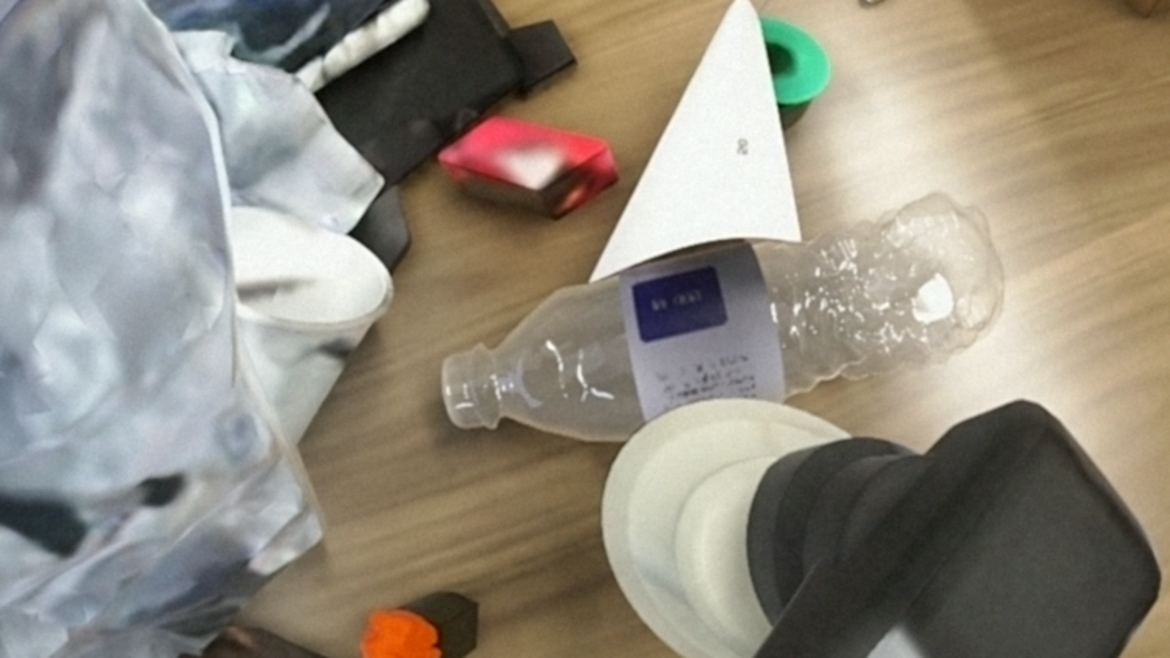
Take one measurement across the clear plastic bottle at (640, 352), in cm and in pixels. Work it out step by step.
Real span: about 21.1 cm
Edges: (445, 402), (1001, 261)
Span in the image = sqrt((1001 - 445)^2 + (402 - 261)^2) = 574 px
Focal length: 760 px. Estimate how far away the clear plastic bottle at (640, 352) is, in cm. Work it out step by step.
Depth = focal length * real span / span in the image = 760 * 21.1 / 574 = 27.9 cm
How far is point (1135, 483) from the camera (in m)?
0.288
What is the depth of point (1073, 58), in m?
0.361
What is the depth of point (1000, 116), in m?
0.348
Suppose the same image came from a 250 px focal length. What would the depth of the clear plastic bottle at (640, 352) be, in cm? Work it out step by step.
Depth = focal length * real span / span in the image = 250 * 21.1 / 574 = 9.2 cm
